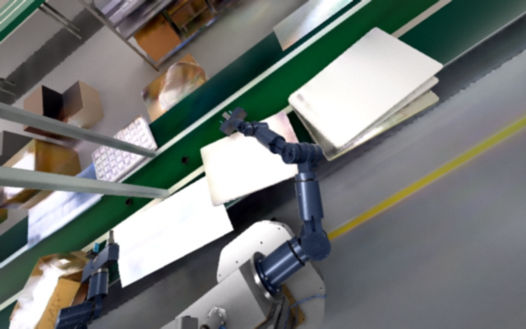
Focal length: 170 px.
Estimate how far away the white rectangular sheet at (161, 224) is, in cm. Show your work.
Real span ≈ 34.4 cm
Edge pixels: (152, 206), (179, 258)
Apparent span = √((179 − 152)² + (258 − 206)²) = 59 px
Depth = focal length × real span ÷ apparent span = 170 × 34.4 ÷ 59 = 99.1 cm
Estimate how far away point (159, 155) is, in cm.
109.8
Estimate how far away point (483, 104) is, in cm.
122.5
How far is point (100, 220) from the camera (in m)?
1.099
